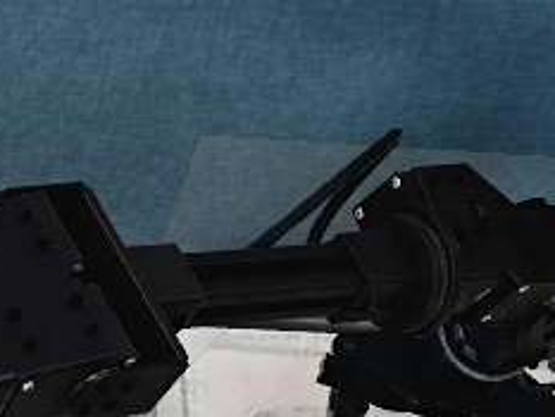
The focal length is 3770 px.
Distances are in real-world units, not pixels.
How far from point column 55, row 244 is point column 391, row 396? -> About 0.30 m, straight-line.
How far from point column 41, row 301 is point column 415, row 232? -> About 0.18 m, straight-line.
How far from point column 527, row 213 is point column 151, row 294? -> About 0.20 m, straight-line.
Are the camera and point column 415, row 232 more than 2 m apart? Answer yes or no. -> No.
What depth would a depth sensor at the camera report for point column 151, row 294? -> It's roughly 1.26 m from the lens.
